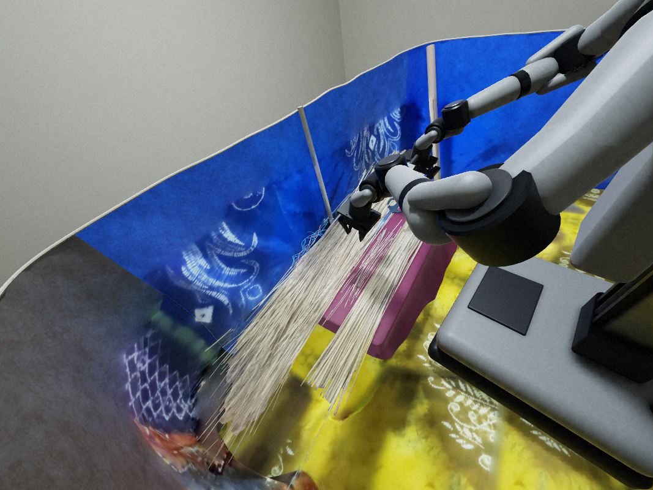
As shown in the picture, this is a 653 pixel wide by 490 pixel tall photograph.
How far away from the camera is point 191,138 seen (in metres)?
1.803

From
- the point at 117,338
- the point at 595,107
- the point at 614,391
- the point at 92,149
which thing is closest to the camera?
the point at 595,107

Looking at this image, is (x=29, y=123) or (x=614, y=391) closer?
(x=614, y=391)

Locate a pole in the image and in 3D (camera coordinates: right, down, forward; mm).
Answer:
(316, 163), at (-32, -269, 815)

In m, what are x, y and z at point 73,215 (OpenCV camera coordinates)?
(-1.481, -0.175, 1.467)

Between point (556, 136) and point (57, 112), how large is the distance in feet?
6.532

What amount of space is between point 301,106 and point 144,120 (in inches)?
55.93

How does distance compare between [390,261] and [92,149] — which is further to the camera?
[92,149]

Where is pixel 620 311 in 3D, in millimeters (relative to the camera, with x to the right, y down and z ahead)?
(626, 141, 521)

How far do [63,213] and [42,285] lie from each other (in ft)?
4.939

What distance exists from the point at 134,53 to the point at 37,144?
705mm

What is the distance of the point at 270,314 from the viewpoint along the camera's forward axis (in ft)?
2.375

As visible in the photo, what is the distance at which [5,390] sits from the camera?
0.273 metres

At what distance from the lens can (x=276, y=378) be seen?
61.8 cm

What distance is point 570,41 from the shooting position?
1.824 ft

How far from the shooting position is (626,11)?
1.468ft

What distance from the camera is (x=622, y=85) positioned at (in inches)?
7.33

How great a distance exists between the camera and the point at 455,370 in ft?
2.398
